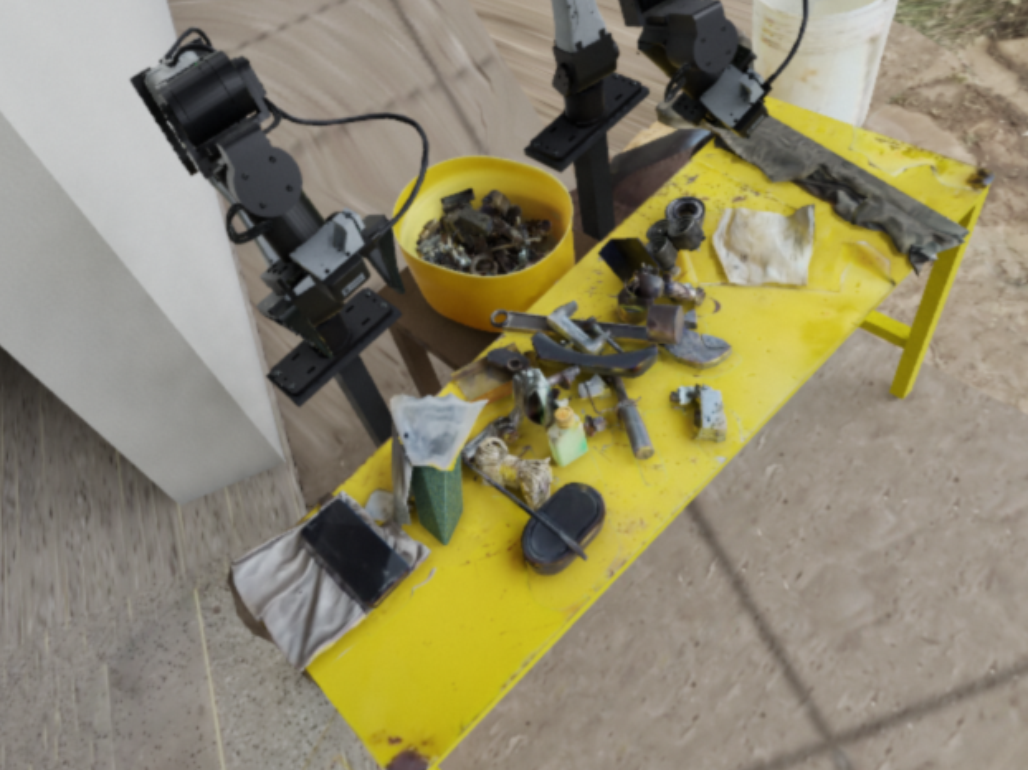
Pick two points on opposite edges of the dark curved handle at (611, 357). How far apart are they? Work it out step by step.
True size ≈ 15.6 cm
Edge pixels: (533, 350), (655, 362)
Apparent size = √((655 − 533)² + (362 − 350)²) = 123 px
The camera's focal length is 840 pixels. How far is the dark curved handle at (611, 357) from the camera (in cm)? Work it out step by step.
Distance = focal length × true size ÷ apparent size = 840 × 15.6 ÷ 123 = 106.5 cm
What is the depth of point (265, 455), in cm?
177.3
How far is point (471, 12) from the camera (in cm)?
250.3
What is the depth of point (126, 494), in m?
1.878
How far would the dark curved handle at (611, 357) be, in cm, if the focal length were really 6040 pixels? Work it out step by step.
Distance = focal length × true size ÷ apparent size = 6040 × 15.6 ÷ 123 = 766.0 cm
